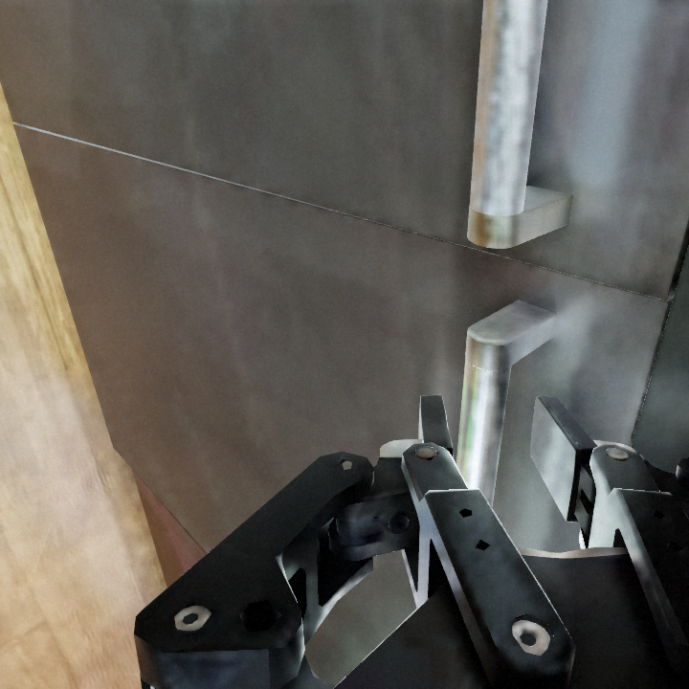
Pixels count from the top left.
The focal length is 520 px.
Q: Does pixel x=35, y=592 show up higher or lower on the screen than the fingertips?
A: lower
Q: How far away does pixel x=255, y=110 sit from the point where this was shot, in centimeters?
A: about 23.6 cm
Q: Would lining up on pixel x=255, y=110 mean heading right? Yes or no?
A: no
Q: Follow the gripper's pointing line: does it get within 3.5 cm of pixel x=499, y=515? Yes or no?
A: no
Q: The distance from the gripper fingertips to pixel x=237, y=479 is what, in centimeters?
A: about 29.9 cm
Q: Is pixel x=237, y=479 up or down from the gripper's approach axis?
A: down
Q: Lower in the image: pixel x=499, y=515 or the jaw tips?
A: pixel x=499, y=515
